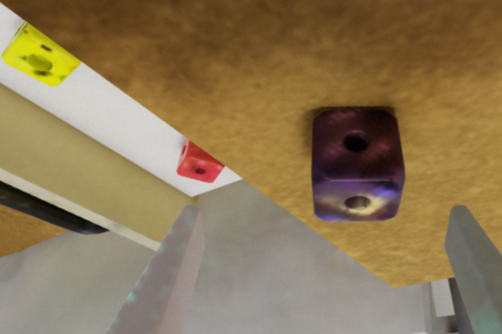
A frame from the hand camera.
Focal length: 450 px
Compared with the jaws, the purple block at pixel 348,142 is off to the right.
To be level with the purple block at pixel 348,142, the gripper must still advance 5 centimetres.
To center the surface at 328,96 on the tool axis, the gripper moves 0 centimetres to the right and 2 centimetres up.
The surface at 50,88 lies to the gripper's left.
Seen from the wrist camera, the surface at 236,219 is offset from the fingertips by 10 centimetres to the left.
The z-distance from the camera to the surface at 50,88 is 35 centimetres.
